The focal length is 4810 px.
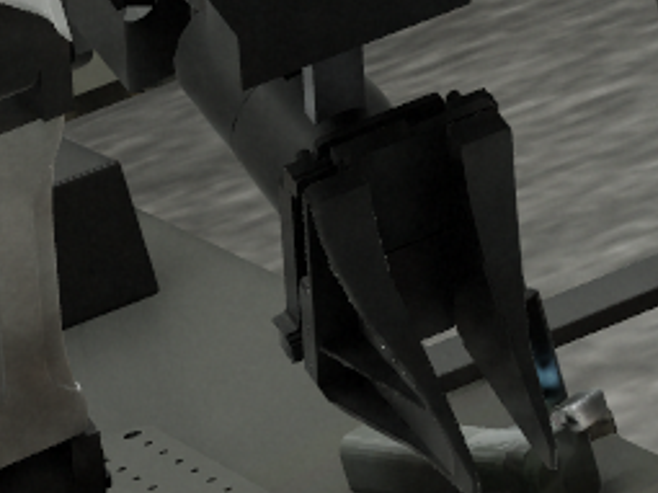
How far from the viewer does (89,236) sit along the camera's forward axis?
296.4 centimetres

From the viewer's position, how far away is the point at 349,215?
5.433 ft

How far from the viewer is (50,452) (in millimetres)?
2202

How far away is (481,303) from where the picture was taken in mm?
1698

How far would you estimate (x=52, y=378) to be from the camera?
2.164 meters

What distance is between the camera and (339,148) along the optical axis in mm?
1667

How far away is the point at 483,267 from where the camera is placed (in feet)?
5.522

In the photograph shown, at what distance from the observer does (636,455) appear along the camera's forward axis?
8.033ft

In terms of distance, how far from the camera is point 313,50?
5.444 ft
